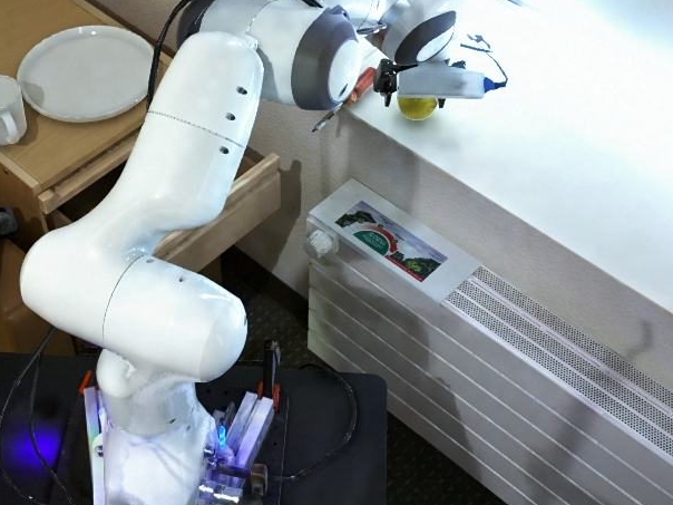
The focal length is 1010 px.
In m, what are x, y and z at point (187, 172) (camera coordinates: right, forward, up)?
(-0.149, 1.008, 0.081)

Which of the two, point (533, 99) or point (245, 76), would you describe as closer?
point (245, 76)

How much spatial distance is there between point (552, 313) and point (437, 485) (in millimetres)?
617

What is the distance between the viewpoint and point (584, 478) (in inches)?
68.51

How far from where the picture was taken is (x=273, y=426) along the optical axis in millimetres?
1406

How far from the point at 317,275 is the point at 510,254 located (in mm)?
415

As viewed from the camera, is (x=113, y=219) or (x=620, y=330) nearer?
(x=113, y=219)

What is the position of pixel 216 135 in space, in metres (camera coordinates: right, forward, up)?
(-0.121, 1.016, 0.118)

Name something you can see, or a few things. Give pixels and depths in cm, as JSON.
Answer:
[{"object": "white plate", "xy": [87, 89], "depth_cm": 185.1}]

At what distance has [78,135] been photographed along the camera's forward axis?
70.36 inches

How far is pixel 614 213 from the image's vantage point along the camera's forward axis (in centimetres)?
164.6

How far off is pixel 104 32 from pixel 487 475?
3.716 ft

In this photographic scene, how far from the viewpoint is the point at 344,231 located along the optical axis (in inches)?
71.83

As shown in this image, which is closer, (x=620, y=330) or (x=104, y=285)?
(x=104, y=285)

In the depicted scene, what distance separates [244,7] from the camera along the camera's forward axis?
110.6 centimetres

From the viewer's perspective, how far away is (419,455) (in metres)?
2.223

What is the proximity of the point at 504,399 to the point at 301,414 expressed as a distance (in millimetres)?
475

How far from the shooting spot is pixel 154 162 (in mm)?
1009
